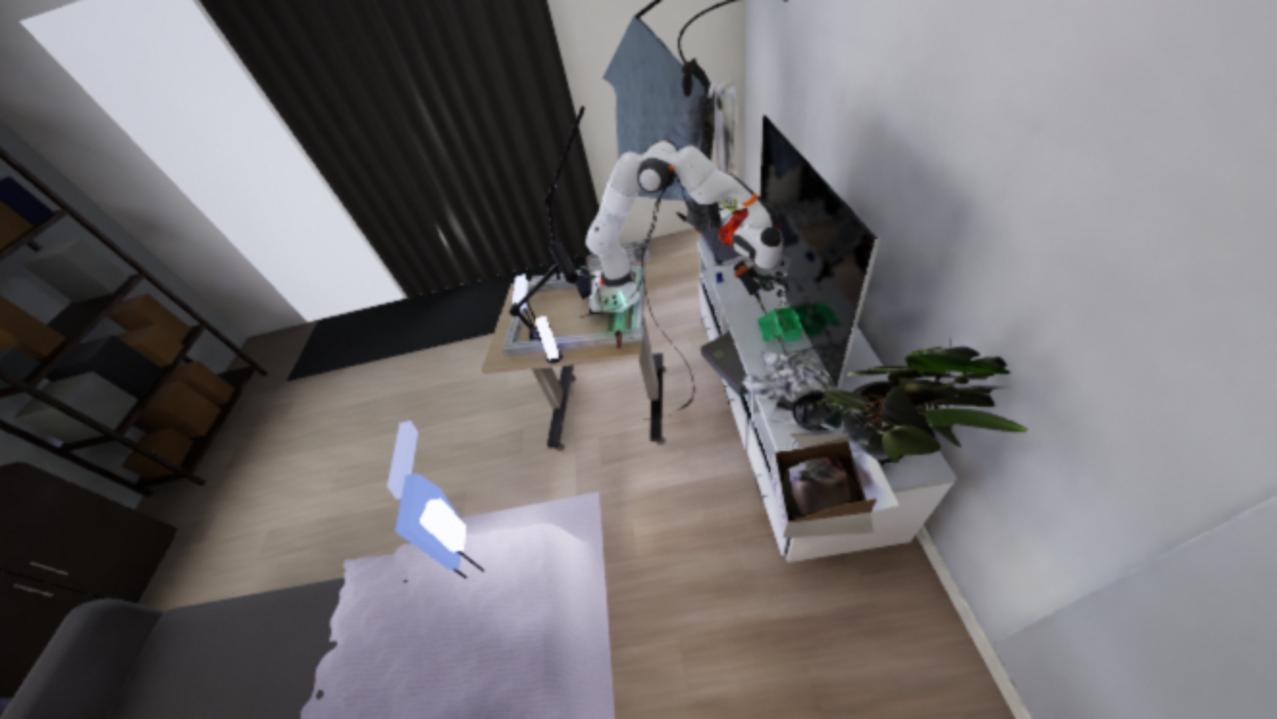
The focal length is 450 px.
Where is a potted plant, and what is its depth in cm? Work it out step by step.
Position in the image: (906, 411)
Edge pixels: (907, 355), (931, 452)
Apparent span = √((931 - 907)² + (452 - 355)²) = 100 px
Real span ≈ 25.0 cm
Distance = focal length · real span / apparent span = 450 · 25.0 / 100 = 112.5 cm
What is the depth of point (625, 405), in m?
2.600
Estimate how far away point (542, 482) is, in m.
2.390
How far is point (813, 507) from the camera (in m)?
1.290
